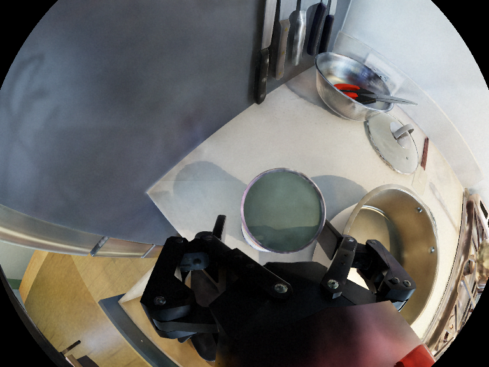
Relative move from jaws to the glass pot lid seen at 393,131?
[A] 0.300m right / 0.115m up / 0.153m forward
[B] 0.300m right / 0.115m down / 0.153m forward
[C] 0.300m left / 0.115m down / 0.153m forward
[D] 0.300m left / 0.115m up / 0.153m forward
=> [A] 0.300m right / 0.115m up / 0.153m forward
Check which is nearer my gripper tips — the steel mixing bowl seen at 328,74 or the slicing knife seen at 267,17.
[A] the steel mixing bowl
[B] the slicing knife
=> [B] the slicing knife
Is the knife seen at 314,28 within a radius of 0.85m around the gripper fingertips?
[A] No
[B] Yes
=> [B] Yes
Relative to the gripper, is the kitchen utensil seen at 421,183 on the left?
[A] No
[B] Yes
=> [A] No
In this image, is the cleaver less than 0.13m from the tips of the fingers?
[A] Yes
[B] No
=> [B] No
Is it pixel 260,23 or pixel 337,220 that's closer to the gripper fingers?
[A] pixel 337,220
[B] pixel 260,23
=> [A] pixel 337,220
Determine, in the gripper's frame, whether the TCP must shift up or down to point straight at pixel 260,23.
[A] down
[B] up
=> [B] up
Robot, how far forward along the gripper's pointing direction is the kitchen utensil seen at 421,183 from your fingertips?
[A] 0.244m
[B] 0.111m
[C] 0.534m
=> [B] 0.111m
